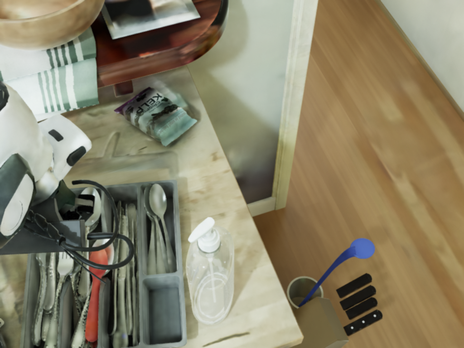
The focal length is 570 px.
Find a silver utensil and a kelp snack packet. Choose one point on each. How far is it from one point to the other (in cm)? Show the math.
Silver utensil: at (50, 281), depth ≈ 96.5 cm
Kelp snack packet: at (160, 118), depth ≈ 113.3 cm
Gap in the image plane ≈ 33.3 cm
Depth gap = 113.3 - 96.5 = 16.8 cm
Total distance = sqrt(gap in the image plane^2 + depth gap^2) = sqrt(33.3^2 + 16.8^2) = 37.3 cm
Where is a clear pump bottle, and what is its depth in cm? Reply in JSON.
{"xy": [210, 282], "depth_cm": 79.9}
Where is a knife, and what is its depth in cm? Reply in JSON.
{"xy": [112, 321], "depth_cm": 92.4}
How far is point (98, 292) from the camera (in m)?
0.950
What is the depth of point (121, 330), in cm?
92.1
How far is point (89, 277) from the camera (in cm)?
98.3
